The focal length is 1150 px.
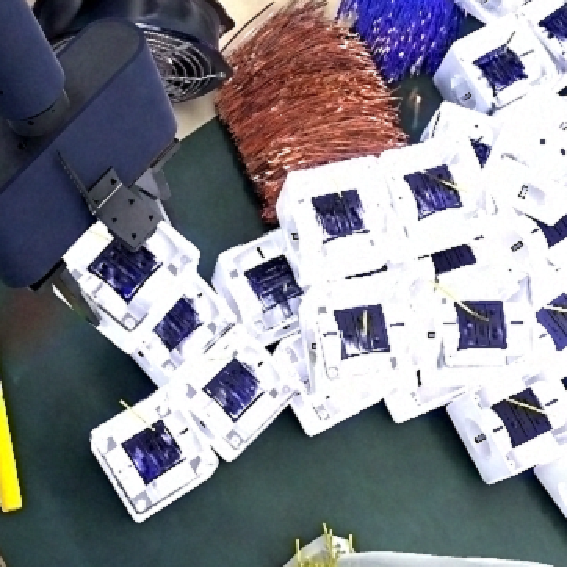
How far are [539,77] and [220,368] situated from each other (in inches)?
16.55

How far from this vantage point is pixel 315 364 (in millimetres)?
914

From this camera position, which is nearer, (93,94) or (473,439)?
(93,94)

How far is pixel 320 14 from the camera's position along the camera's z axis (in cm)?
111.9

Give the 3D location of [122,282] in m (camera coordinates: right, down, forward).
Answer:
(-0.112, 0.000, 0.801)

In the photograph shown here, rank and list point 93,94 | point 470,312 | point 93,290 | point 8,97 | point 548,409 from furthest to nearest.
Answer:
point 548,409, point 470,312, point 93,290, point 93,94, point 8,97

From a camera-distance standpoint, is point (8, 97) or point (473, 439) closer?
point (8, 97)

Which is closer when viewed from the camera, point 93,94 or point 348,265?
point 93,94

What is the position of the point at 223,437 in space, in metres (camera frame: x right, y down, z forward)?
(-0.048, 0.122, 0.920)

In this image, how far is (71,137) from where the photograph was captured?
0.656 metres

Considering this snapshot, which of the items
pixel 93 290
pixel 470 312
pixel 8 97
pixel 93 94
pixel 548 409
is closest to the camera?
pixel 8 97

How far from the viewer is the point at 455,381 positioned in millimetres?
935

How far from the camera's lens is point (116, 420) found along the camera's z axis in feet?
3.025

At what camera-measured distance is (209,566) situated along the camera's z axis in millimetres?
964

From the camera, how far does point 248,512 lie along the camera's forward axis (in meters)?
0.981

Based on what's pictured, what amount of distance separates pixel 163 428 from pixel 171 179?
24.7cm

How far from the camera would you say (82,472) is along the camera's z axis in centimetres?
97.0

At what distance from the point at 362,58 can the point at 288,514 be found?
432 millimetres

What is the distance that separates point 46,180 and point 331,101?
451 millimetres

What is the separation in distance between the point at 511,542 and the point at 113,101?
0.554 metres

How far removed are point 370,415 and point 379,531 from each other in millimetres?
98

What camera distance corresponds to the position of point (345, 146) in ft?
3.446

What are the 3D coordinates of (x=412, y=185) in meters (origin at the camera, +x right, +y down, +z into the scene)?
(0.105, -0.080, 0.942)
